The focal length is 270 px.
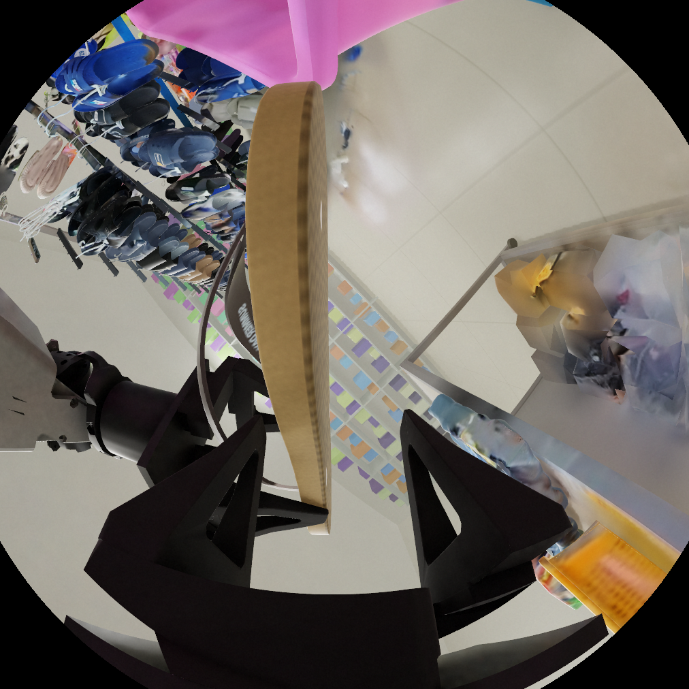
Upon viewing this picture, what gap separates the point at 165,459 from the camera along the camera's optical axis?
123 mm

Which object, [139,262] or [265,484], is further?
[139,262]

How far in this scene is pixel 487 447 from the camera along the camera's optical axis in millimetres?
331

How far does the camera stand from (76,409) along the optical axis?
120 millimetres

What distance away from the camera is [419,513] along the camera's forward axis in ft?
0.277

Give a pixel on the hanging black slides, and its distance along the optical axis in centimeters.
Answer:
[101, 227], 54.9 centimeters

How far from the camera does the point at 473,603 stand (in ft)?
0.127

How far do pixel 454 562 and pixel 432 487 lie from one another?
0.038 meters

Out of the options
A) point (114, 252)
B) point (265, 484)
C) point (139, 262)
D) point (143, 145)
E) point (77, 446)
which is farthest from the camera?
point (139, 262)

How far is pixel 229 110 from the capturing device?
0.649m

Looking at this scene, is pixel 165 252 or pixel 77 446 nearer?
pixel 77 446

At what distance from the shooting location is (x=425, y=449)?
0.269 feet

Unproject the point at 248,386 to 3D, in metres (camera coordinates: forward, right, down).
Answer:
(0.192, -0.071, 0.031)

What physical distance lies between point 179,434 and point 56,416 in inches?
3.76

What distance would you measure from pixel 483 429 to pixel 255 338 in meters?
0.360

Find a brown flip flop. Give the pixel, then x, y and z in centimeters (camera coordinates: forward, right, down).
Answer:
[295, 343], at (6.6, -1.2, 0.0)

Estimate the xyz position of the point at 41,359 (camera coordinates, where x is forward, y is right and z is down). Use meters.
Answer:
(0.091, -0.181, 0.010)

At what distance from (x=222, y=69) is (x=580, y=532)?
1.479m

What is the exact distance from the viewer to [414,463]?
9.7 cm
